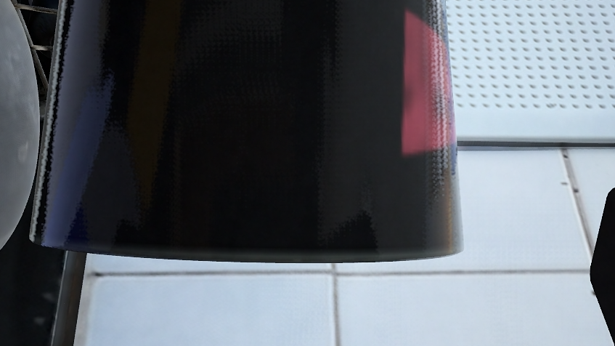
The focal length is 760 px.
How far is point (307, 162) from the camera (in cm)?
11.5
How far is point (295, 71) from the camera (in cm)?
11.5
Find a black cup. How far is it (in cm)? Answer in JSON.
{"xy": [332, 132], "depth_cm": 11.6}
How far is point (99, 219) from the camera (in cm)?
12.0
